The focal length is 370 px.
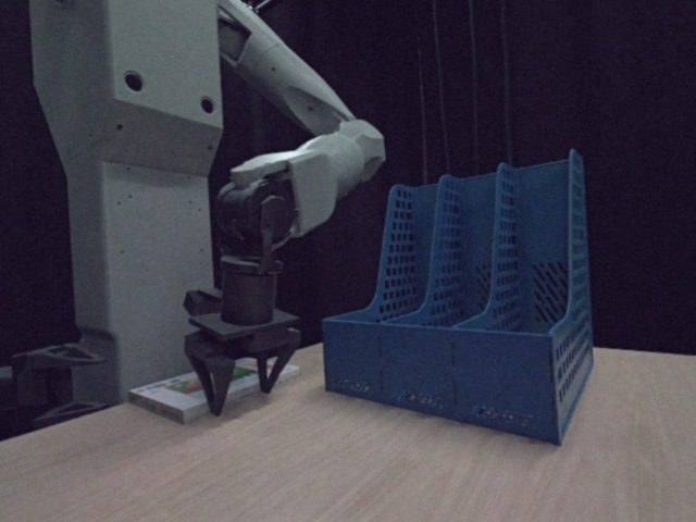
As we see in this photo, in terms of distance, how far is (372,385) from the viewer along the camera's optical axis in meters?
0.41

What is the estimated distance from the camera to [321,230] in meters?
2.17

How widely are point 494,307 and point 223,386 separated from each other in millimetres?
318

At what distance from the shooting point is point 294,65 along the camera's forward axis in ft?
2.57

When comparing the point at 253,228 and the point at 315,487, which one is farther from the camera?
the point at 253,228

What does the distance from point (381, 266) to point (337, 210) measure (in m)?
1.64

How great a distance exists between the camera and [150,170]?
0.62 m

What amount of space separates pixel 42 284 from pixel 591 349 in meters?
2.06

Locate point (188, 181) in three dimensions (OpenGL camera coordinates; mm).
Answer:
(-290, 145, -673)

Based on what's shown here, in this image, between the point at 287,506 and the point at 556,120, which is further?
the point at 556,120

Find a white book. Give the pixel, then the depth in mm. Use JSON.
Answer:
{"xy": [183, 395], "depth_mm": 428}

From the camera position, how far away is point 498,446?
30.4cm

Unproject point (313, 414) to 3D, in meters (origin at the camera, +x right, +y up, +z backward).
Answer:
(-0.036, -0.162, -0.388)

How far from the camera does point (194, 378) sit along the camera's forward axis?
0.49m

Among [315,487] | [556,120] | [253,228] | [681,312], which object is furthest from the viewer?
[556,120]

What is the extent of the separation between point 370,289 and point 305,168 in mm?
1802

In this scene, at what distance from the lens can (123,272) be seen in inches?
22.84

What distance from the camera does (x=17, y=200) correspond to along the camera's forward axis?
5.219 feet
